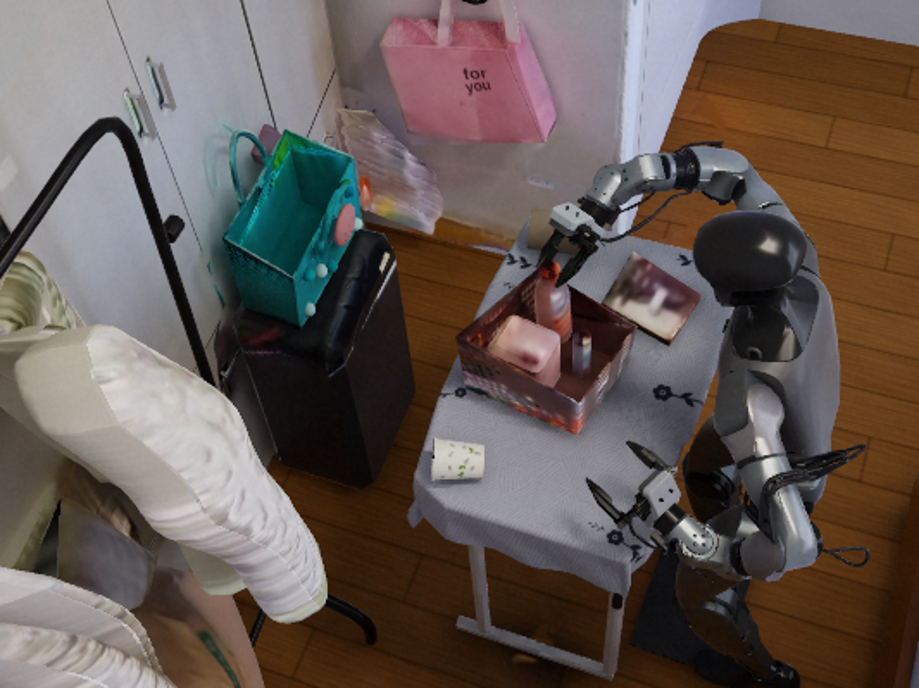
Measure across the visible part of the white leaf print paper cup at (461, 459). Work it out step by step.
Actual size: about 8.2 cm
Edge pixels: (432, 459), (484, 459)
Size in the image = 484 - 432 = 52 px
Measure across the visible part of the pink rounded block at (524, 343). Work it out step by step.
Actual size: about 12.1 cm
Edge pixels: (499, 329), (560, 363)
Size in the image = sqrt((560 - 499)^2 + (363 - 329)^2) = 70 px
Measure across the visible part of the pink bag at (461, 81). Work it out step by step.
Actual size: about 32.4 cm
Edge pixels: (398, 102), (535, 57)
Size in the image = sqrt((535 - 398)^2 + (102 - 57)^2) = 144 px
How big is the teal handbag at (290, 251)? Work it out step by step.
Actual size: about 37.4 cm
Edge pixels: (285, 324), (299, 134)
Size in the image = sqrt((299 - 285)^2 + (324 - 134)^2) = 191 px
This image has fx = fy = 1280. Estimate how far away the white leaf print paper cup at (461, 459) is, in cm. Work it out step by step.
Distance from the camera = focal length * actual size / size in the image = 1280 * 8.2 / 52 = 201.8 cm
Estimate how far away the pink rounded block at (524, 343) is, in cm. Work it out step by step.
Distance from the camera = focal length * actual size / size in the image = 1280 * 12.1 / 70 = 221.3 cm
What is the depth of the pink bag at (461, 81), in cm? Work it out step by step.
Distance from the camera = focal length * actual size / size in the image = 1280 * 32.4 / 144 = 288.0 cm
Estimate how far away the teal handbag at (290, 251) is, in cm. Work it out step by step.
Distance from the camera = focal length * actual size / size in the image = 1280 * 37.4 / 191 = 250.6 cm
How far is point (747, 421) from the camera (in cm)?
174.3
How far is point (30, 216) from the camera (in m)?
1.414
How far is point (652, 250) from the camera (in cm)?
230.7
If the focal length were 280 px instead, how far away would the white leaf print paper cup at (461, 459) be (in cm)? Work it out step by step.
Distance from the camera = focal length * actual size / size in the image = 280 * 8.2 / 52 = 44.2 cm
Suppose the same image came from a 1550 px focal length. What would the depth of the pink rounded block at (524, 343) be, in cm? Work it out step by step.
Distance from the camera = focal length * actual size / size in the image = 1550 * 12.1 / 70 = 267.9 cm
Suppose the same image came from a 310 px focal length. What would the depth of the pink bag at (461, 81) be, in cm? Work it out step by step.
Distance from the camera = focal length * actual size / size in the image = 310 * 32.4 / 144 = 69.8 cm
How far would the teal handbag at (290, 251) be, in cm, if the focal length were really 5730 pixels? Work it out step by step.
Distance from the camera = focal length * actual size / size in the image = 5730 * 37.4 / 191 = 1122.0 cm
